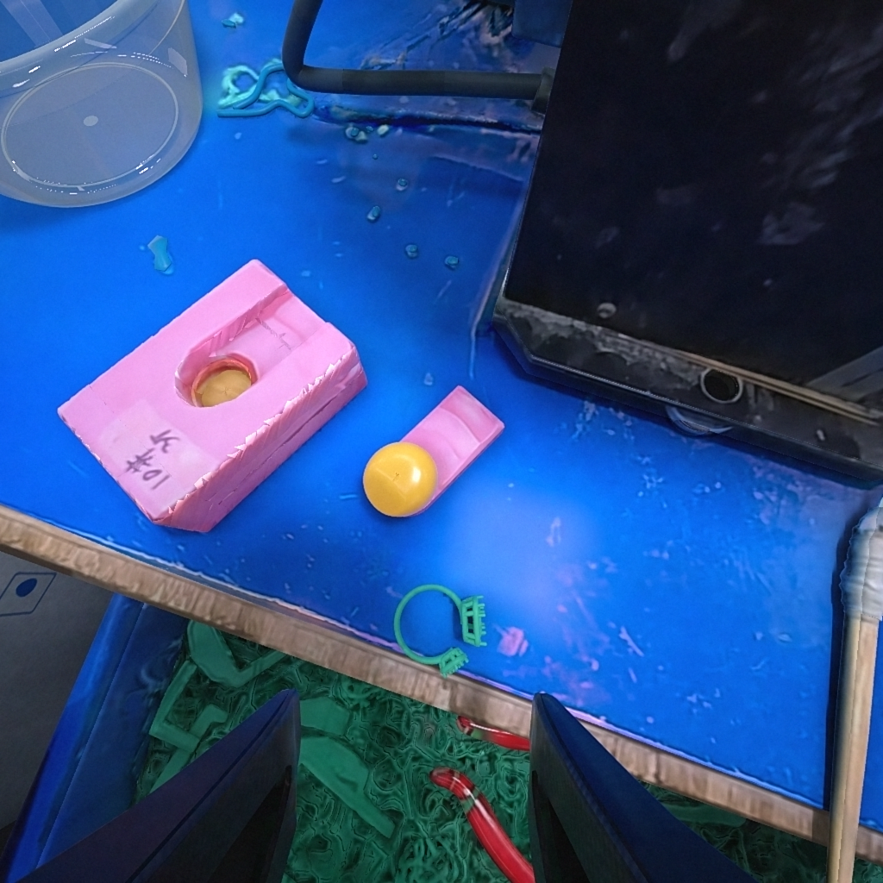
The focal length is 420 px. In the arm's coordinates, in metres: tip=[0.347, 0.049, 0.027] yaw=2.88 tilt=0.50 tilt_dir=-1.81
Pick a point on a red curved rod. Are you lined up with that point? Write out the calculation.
Red curved rod: at (445, 774)
Where the gripper would land: (419, 674)
Gap right in the picture ≈ 0.011 m
Gap up in the picture ≈ -0.064 m
Picture right, in the arm's axes = (cos(yaw), sin(yaw)) = (cos(2.88), sin(2.88)) = (-0.966, 0.259)
Picture up, in the arm's axes = (-sin(yaw), cos(yaw)) = (-0.259, -0.966)
Move = gap right · picture right + gap up · picture up = 0.011 · (-0.966, 0.259) + (-0.064) · (-0.259, -0.966) = (0.006, 0.065) m
Goal = tip + move = (0.347, 0.049) + (0.006, 0.065) = (0.353, 0.114) m
Length of the move = √(0.006² + 0.065²) = 0.065 m
Lined up (within 0.02 m)? 0.065 ≥ 0.02, so no
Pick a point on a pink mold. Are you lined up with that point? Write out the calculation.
Pink mold: at (219, 353)
Where the gripper would land: (419, 674)
Gap right in the picture ≈ -0.062 m
Gap up in the picture ≈ 0.089 m
Picture right, in the arm's axes = (cos(yaw), sin(yaw)) = (cos(2.88), sin(2.88)) = (-0.966, 0.259)
Picture up, in the arm's axes = (-sin(yaw), cos(yaw)) = (-0.259, -0.966)
Move = gap right · picture right + gap up · picture up = -0.062 · (-0.966, 0.259) + 0.089 · (-0.259, -0.966) = (0.037, -0.102) m
Goal = tip + move = (0.347, 0.049) + (0.037, -0.102) = (0.384, -0.053) m
Length of the move = √(0.037² + (-0.102)²) = 0.109 m
Lined up (within 0.02 m)? 0.109 ≥ 0.02, so no
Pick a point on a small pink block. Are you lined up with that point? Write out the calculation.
Small pink block: at (403, 479)
Where the gripper would land: (419, 674)
Gap right in the picture ≈ -0.006 m
Gap up in the picture ≈ 0.052 m
Picture right, in the arm's axes = (cos(yaw), sin(yaw)) = (cos(2.88), sin(2.88)) = (-0.966, 0.259)
Picture up, in the arm's axes = (-sin(yaw), cos(yaw)) = (-0.259, -0.966)
Move = gap right · picture right + gap up · picture up = -0.006 · (-0.966, 0.259) + 0.052 · (-0.259, -0.966) = (-0.008, -0.052) m
Goal = tip + move = (0.347, 0.049) + (-0.008, -0.052) = (0.339, -0.003) m
Length of the move = √((-0.008)² + (-0.052)²) = 0.053 m
Lined up (within 0.02 m)? 0.053 ≥ 0.02, so no
